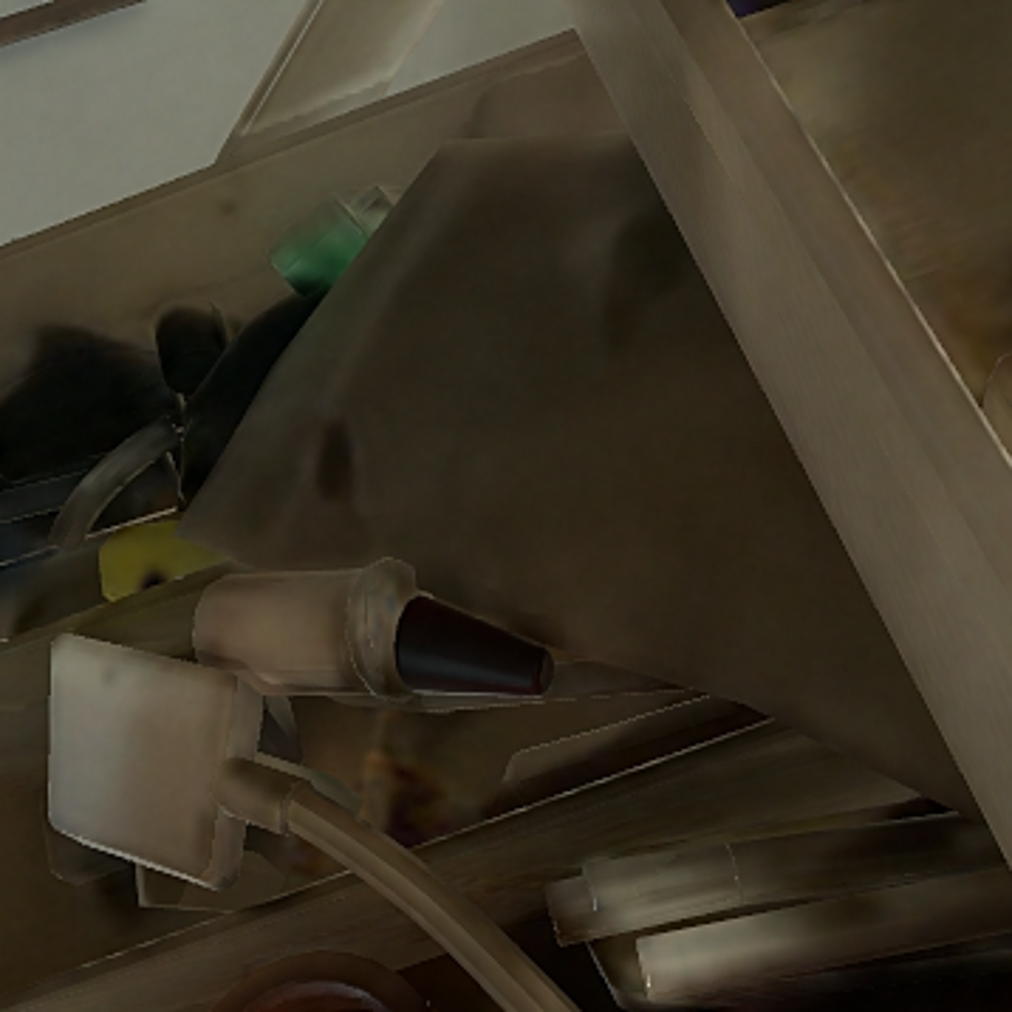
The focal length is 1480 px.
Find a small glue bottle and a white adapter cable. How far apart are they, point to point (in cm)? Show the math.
Small glue bottle: pixel (374, 643), depth ≈ 13.9 cm
White adapter cable: pixel (156, 753), depth ≈ 14.4 cm
Offset across the image ≈ 2.4 cm
Depth offset = 14.4 - 13.9 = 0.5 cm
Distance = √(offset across the image² + depth offset²) = √(2.4² + 0.5²) = 2.5 cm
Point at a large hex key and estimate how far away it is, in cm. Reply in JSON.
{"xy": [24, 26], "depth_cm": 39.5}
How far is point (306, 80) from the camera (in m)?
0.180
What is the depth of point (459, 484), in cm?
14.8
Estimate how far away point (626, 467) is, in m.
0.144
